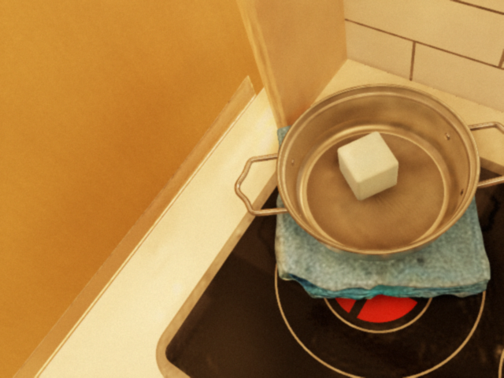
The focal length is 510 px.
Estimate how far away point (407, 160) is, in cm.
29.1
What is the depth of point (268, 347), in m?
0.267
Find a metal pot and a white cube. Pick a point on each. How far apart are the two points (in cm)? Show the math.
Metal pot: pixel (427, 154), depth ≈ 29.0 cm
White cube: pixel (362, 164), depth ≈ 26.8 cm
Offset in the image plane ≈ 4.2 cm
Depth offset = 29.0 - 26.8 = 2.2 cm
Straight-line distance = √(offset in the image plane² + depth offset²) = √(4.2² + 2.2²) = 4.7 cm
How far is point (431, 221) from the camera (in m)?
0.272
